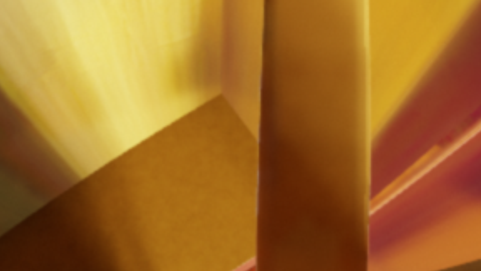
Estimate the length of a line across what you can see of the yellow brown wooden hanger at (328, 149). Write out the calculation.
Actual size ≈ 1.4 cm
Opposite edges: (257, 148), (370, 151)
Size in the image = sqrt((370 - 257)^2 + (151 - 148)^2) = 113 px
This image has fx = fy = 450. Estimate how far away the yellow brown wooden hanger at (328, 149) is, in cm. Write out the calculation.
Distance = focal length * actual size / size in the image = 450 * 1.4 / 113 = 5.6 cm
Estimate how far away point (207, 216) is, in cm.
122.9
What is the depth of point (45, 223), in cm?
114.7
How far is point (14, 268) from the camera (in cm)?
109.3
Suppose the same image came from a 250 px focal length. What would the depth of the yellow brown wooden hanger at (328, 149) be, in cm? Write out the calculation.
Distance = focal length * actual size / size in the image = 250 * 1.4 / 113 = 3.1 cm
